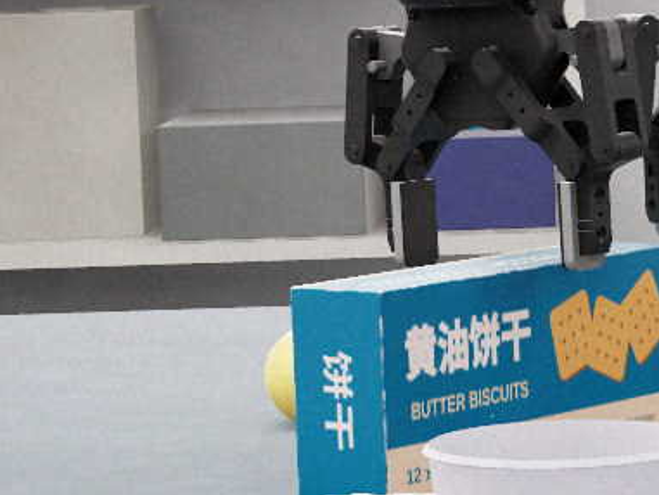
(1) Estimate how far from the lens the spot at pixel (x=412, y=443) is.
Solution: Around 1.53 m
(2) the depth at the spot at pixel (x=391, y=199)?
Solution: Around 1.62 m
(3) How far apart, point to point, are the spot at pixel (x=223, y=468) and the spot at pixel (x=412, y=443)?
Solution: Around 0.16 m
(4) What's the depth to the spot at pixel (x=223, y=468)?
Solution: Around 1.66 m
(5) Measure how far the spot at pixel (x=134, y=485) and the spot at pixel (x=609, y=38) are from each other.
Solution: Around 0.29 m
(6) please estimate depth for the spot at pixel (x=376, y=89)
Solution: Around 1.63 m
